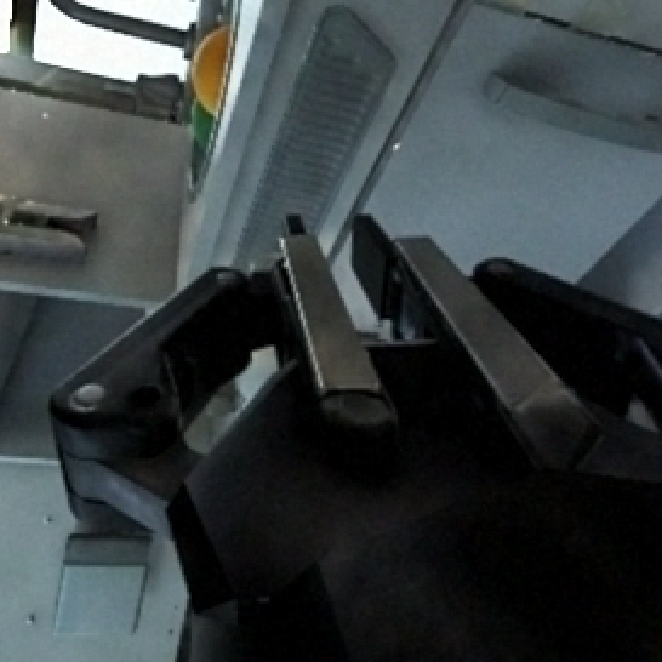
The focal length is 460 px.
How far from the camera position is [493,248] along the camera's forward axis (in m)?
0.327

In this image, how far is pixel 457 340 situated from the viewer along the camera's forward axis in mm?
92

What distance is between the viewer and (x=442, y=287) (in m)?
0.104

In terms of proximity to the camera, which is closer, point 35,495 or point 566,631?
point 566,631

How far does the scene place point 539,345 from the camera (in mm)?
136

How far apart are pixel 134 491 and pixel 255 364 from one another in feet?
0.977

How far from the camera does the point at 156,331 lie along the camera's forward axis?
97 mm

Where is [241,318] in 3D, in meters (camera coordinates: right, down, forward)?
(-0.025, -0.006, 0.117)

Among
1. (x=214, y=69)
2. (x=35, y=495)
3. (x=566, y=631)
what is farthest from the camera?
(x=35, y=495)

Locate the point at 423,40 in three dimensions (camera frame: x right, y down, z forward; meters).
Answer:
(0.043, -0.142, 0.201)

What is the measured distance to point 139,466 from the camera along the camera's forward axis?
0.268 feet

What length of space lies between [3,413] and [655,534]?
0.556 meters

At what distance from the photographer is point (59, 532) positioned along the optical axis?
50.5 cm

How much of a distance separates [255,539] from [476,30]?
0.228 metres

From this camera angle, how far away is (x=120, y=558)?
1.679ft

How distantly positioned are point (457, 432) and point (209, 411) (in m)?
0.382

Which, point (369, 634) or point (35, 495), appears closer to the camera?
point (369, 634)
